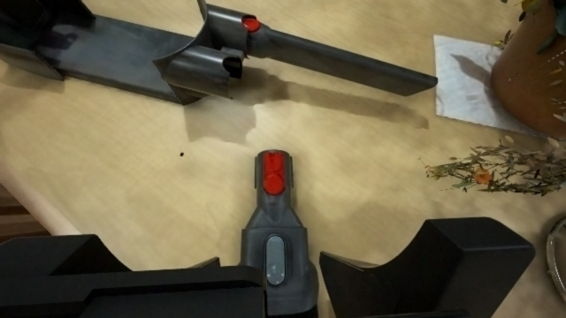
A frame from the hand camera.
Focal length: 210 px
Okay so which is closer to the fingers, the crevice nozzle located at (406, 84) or the white paper sheet located at (467, 62)? the crevice nozzle
Q: Based on the wrist camera image, which vertical direction must the end effector shift to point directly at the wire towel holder located at (553, 272)? down
How far in front of the end effector tip, along its axis, is pixel (286, 235)? I need it in cm. Say it as you would aloud. three centimetres
How far to the left or right of where the gripper is pointing is the wire towel holder located at (553, 272)? I need it in cm. Say it as you would aloud. twenty-eight centimetres to the right
